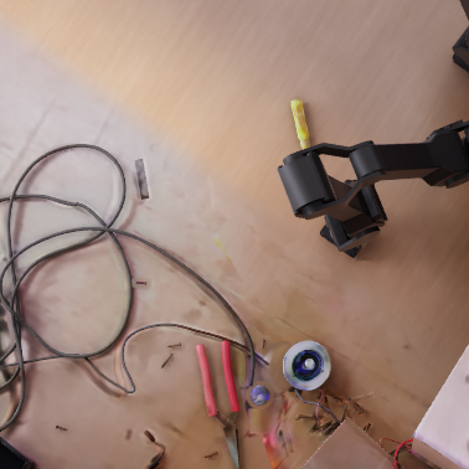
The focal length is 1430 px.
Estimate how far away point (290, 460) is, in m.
2.126
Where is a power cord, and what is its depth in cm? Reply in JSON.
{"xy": [17, 323], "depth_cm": 215.8}
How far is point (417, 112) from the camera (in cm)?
226.1
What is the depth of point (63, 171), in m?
2.232
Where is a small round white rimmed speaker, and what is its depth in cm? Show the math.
Location: (307, 364)
Opposite edges: (282, 366), (331, 366)
Size in pixels = 331 - 282 = 49 px
Physical size ≈ 7.2 cm
Depth = focal length × physical size / size in pixels = 1430 × 7.2 / 49 = 210.1 cm
